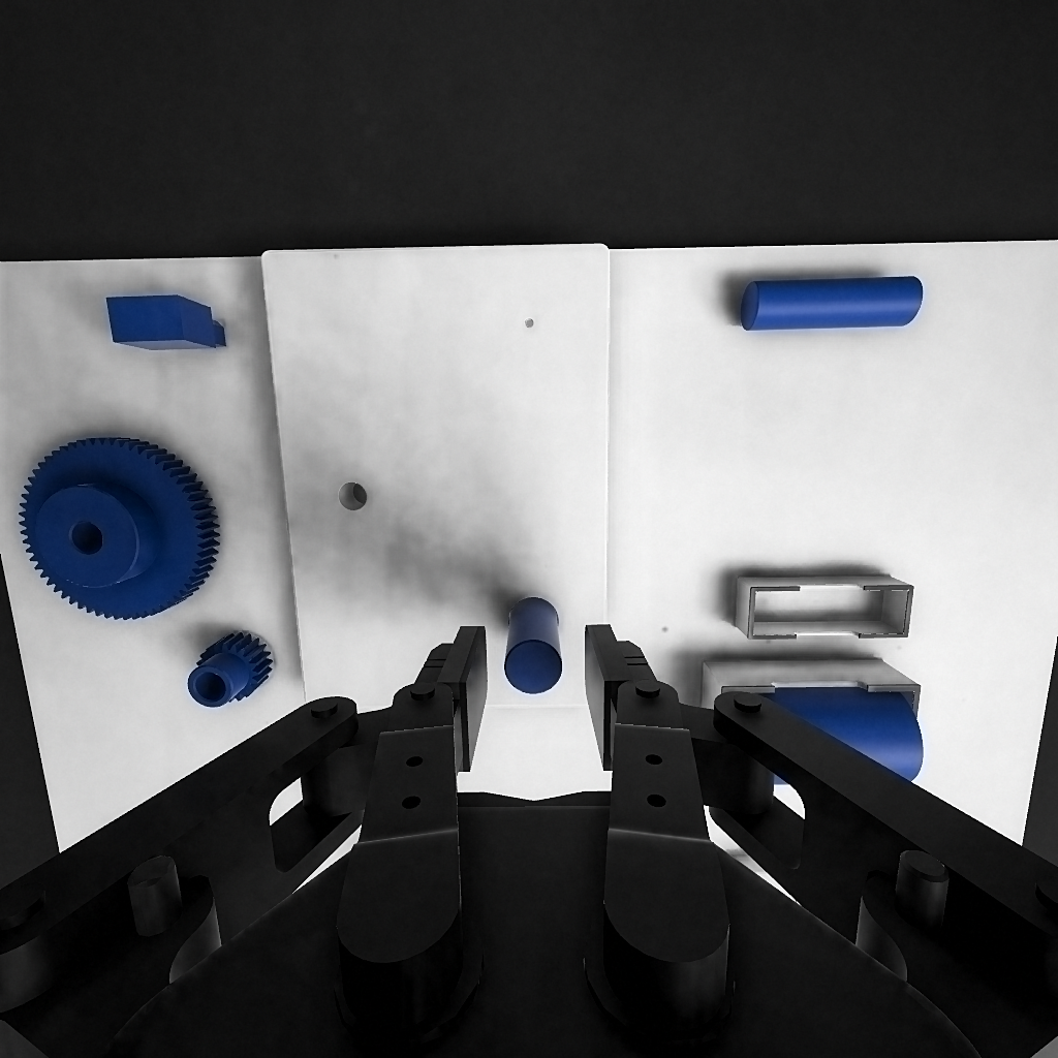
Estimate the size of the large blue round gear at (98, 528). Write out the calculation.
True span ≈ 6.3 cm
Edge pixels: (26, 528), (215, 528)
Span in pixels = 215 - 26 = 189 px
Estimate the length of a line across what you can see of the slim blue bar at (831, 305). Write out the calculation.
True span ≈ 1.4 cm
Edge pixels: (831, 279), (832, 328)
Span in pixels = √((832 - 831)² + (328 - 279)²) = 49 px
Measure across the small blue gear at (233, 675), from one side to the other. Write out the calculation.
True span ≈ 2.2 cm
Edge pixels: (206, 648), (251, 693)
Span in pixels = √((251 - 206)² + (693 - 648)²) = 64 px
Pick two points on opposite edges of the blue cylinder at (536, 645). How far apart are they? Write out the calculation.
True span ≈ 1.5 cm
Edge pixels: (507, 645), (559, 645)
Span in pixels = 559 - 507 = 52 px
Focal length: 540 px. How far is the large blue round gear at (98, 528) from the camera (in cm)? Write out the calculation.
Depth = focal length × true span / span in pixels = 540 × 6.3 / 189 = 18.0 cm
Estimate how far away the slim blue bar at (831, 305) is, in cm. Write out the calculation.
Depth = focal length × true span / span in pixels = 540 × 1.4 / 49 = 15.4 cm
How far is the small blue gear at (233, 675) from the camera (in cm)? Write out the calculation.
Depth = focal length × true span / span in pixels = 540 × 2.2 / 64 = 18.6 cm
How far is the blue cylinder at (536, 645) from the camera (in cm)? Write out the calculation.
Depth = focal length × true span / span in pixels = 540 × 1.5 / 52 = 15.6 cm
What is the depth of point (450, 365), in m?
0.167
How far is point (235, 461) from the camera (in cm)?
18.7
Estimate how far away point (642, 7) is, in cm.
16.7
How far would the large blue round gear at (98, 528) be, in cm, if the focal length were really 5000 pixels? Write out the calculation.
Depth = focal length × true span / span in pixels = 5000 × 6.3 / 189 = 166.7 cm
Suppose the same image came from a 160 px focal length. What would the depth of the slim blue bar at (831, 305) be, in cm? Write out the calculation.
Depth = focal length × true span / span in pixels = 160 × 1.4 / 49 = 4.6 cm
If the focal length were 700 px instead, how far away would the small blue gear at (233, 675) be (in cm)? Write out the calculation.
Depth = focal length × true span / span in pixels = 700 × 2.2 / 64 = 24.1 cm
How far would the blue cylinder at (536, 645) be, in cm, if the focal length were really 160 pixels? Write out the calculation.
Depth = focal length × true span / span in pixels = 160 × 1.5 / 52 = 4.6 cm
